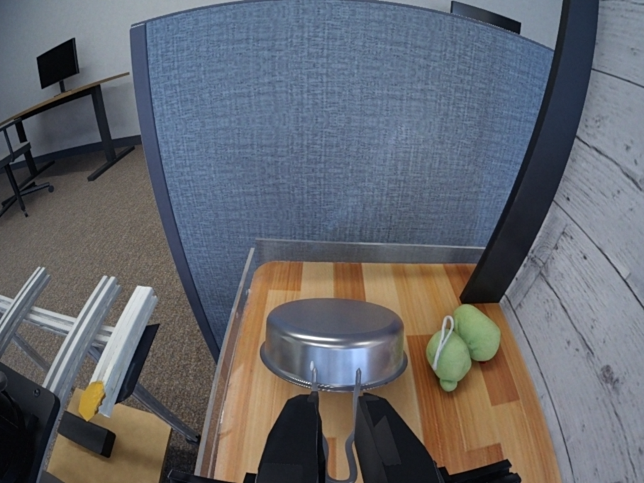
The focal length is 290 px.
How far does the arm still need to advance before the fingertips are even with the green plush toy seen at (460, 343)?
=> Roughly 0.085 metres ahead of the tips.
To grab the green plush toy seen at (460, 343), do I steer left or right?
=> From what I can see, right.
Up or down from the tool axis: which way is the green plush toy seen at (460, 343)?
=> Move the gripper down.
